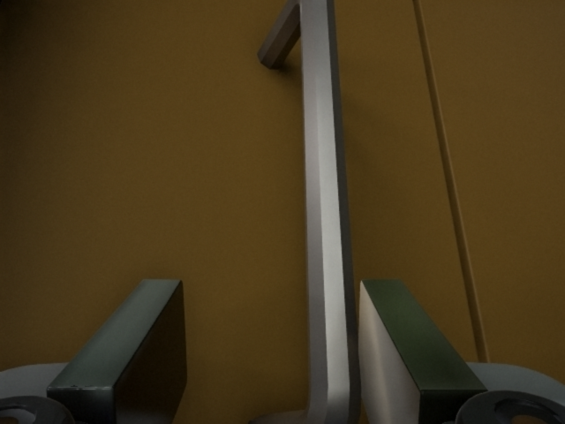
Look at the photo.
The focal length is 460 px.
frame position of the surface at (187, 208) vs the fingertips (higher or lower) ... higher
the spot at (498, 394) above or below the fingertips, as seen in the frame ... below
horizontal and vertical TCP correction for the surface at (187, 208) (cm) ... 2.4 to the left, 1.5 up
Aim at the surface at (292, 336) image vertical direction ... down
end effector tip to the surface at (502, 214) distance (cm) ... 13.6
